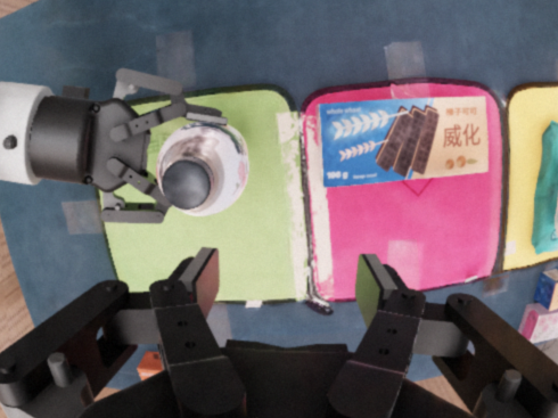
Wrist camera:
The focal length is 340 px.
Robot, is point column 186, row 139 under 3 in from your finger tips? (yes/no) No.
Is the target, point column 334, row 91, left or right of where the fingers are? Right.
How much more must the gripper move forward for its fingers to be level with point column 159, row 175? 2.8 in.
tcp to point column 334, row 91 along the approach axis, how far 11.2 in.
Point column 159, row 175, relative to the gripper: left side or right side? Left.
